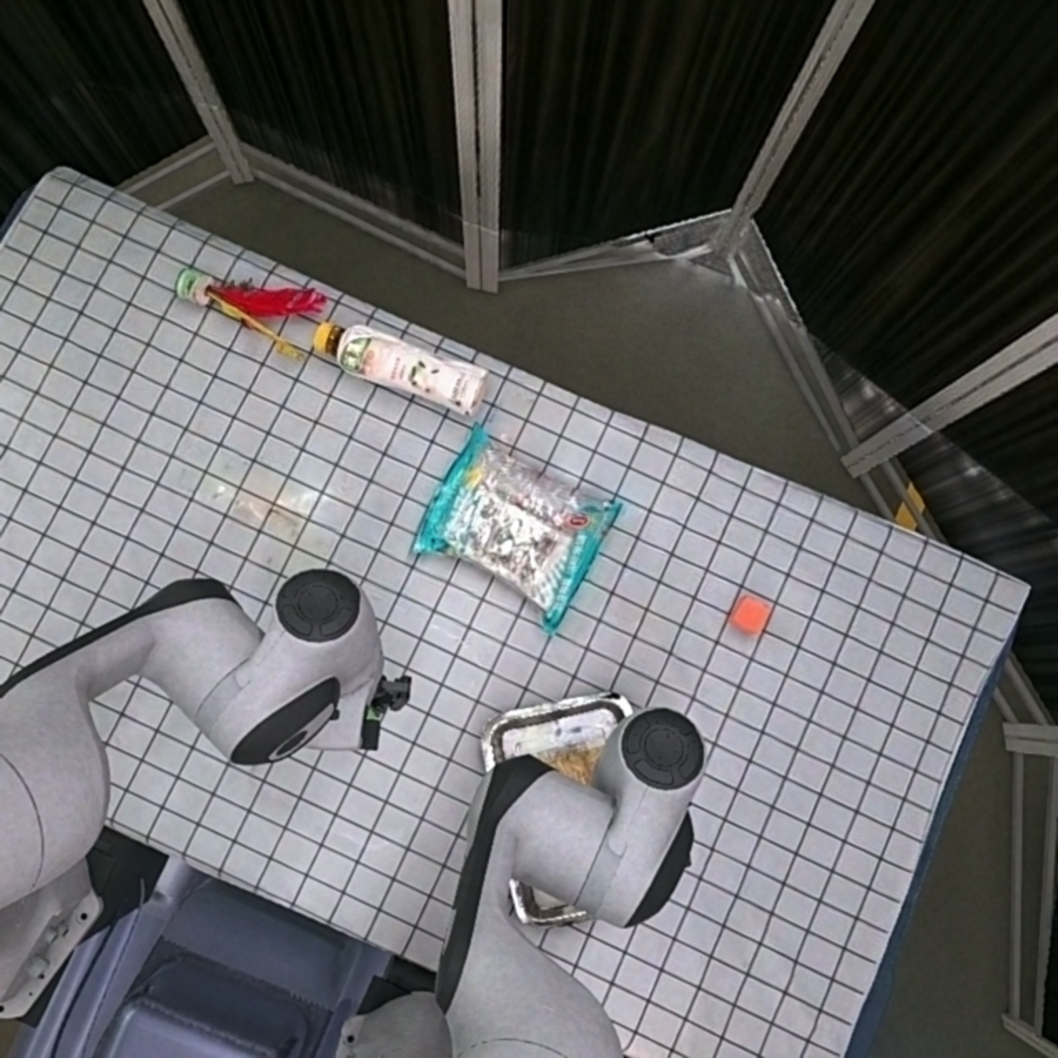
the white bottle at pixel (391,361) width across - 0.06 m
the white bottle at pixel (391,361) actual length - 0.21 m
